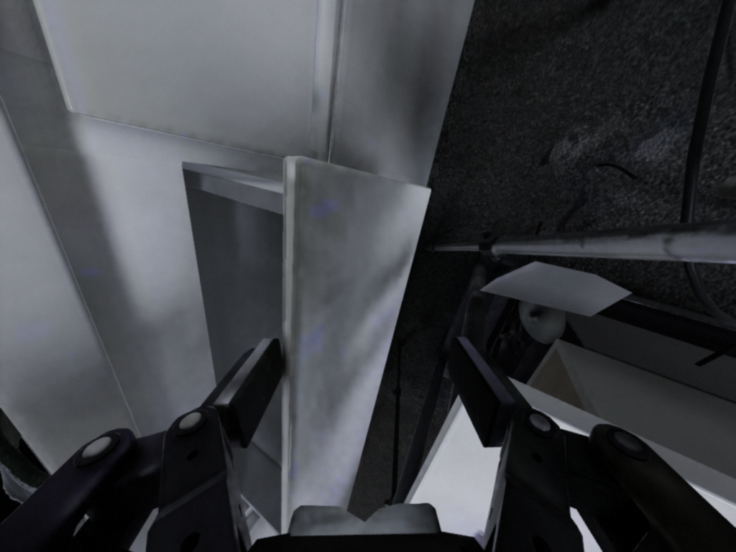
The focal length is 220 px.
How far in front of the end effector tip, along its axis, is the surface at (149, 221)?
0.053 metres.
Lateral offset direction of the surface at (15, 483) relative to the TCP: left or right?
Left.
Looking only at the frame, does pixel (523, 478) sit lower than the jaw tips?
Yes.
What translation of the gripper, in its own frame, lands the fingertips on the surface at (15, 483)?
Left by 0.303 metres, down by 0.158 metres and forward by 0.016 metres.
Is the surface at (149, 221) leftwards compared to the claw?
Yes.
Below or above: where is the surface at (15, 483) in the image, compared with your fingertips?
Below.
